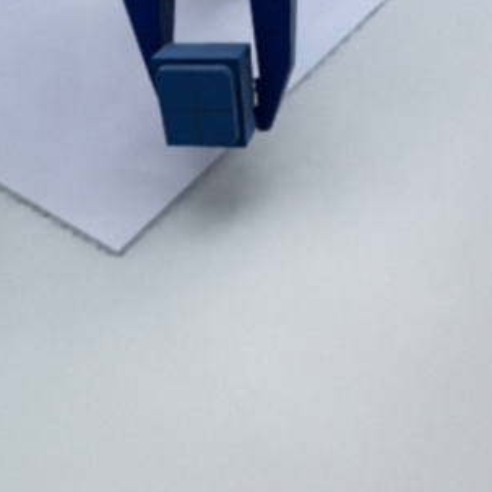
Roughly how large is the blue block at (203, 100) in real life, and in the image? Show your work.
Actual size ≈ 3.7 cm
Endpoints: (203, 42), (203, 147)
Apparent size = 147 - 42 = 105 px
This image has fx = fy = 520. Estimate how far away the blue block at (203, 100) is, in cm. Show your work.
Distance = focal length × actual size / apparent size = 520 × 3.7 / 105 = 18.3 cm
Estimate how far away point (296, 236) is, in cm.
21.2
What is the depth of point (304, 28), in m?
0.285
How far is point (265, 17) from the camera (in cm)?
17.8
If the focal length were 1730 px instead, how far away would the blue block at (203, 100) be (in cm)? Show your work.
Distance = focal length × actual size / apparent size = 1730 × 3.7 / 105 = 61.0 cm
